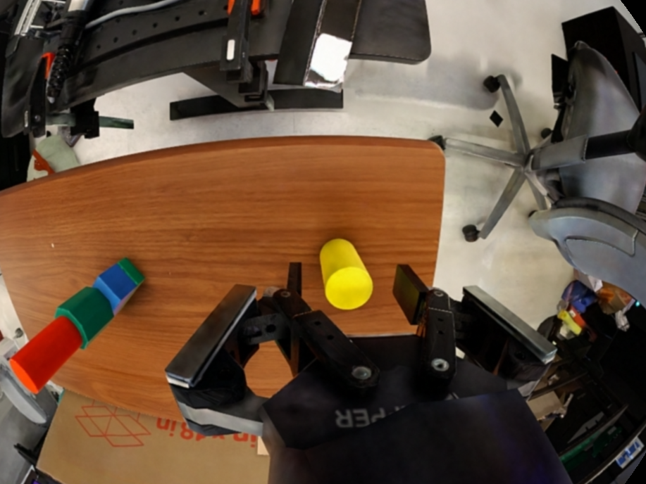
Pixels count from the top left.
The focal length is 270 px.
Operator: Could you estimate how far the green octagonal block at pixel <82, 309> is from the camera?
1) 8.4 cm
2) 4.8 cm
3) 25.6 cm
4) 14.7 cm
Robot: 4
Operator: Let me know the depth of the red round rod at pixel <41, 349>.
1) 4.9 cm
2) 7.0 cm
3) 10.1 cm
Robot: 3
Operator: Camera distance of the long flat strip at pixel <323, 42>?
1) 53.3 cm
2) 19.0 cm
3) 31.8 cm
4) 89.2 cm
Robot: 2
